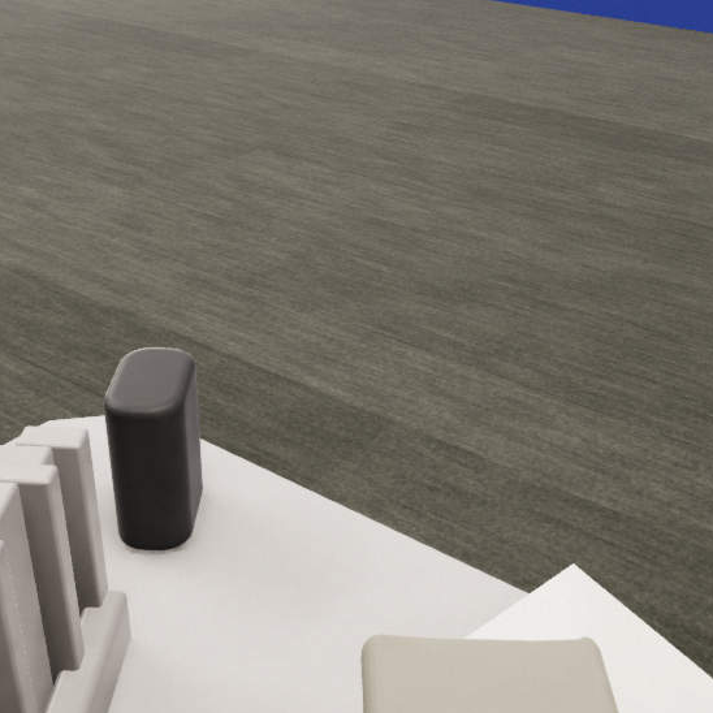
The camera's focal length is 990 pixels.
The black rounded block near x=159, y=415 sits 0.5 meters from the camera.
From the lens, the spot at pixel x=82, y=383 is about 1.8 meters away.
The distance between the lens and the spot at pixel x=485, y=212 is 2.6 meters.
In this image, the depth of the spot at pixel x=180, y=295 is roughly 2.1 meters.
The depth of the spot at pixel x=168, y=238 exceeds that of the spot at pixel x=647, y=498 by 0.8 meters.
